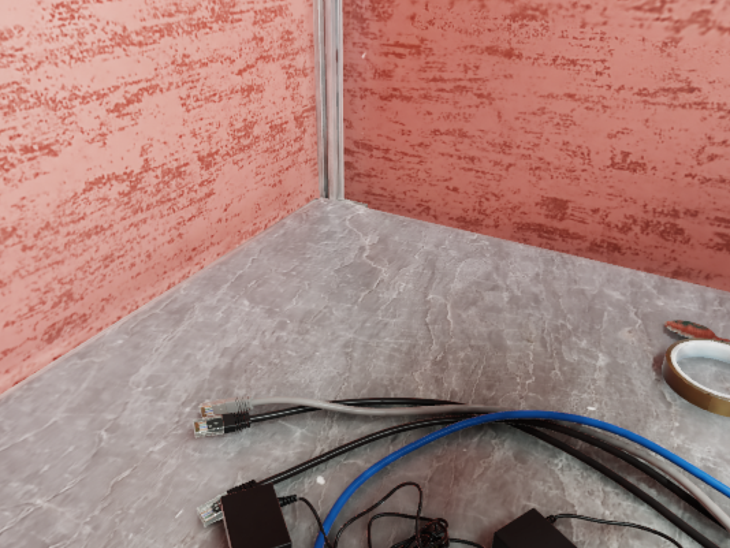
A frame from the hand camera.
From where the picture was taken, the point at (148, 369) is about 54.4 centimeters away.
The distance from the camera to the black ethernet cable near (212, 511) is 40.2 centimeters.
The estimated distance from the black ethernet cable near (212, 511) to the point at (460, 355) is 26.6 centimeters.
